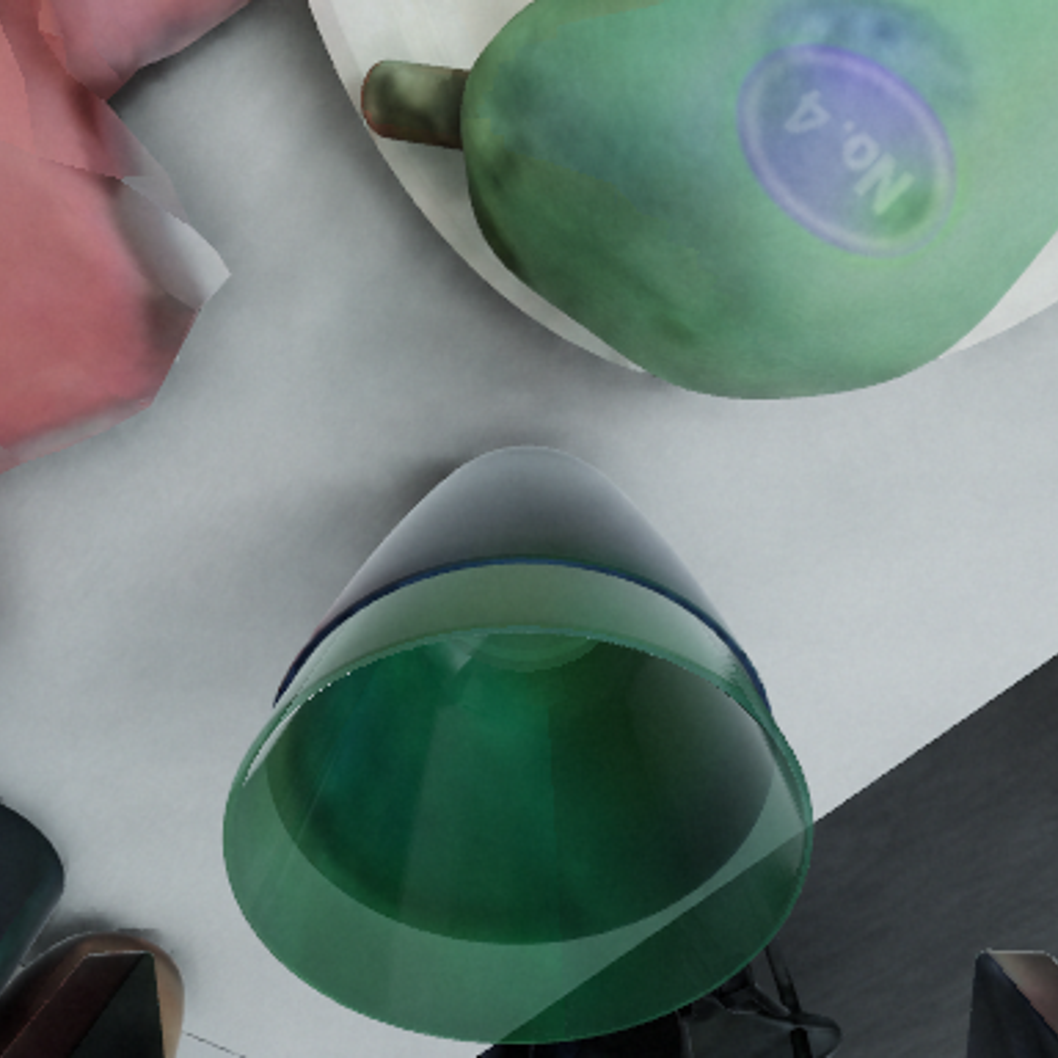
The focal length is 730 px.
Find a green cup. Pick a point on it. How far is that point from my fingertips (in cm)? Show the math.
Where the fingertips would meet: pixel (562, 945), depth ≈ 9.1 cm
Green cup: pixel (467, 767), depth ≈ 15.3 cm
Ahead = object depth − fingertip depth = 15.3 − 9.1 = 6.2 cm
Right of the fingertips ≈ -1.8 cm
Down from the fingertips ≈ -0.2 cm
Total distance = √(ahead² + right² + down²) = √(6.2² + (-1.8)² + (-0.2)²) = 6.5 cm
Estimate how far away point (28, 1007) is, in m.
0.219
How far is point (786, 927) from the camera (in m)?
1.606
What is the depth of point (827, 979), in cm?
169.2
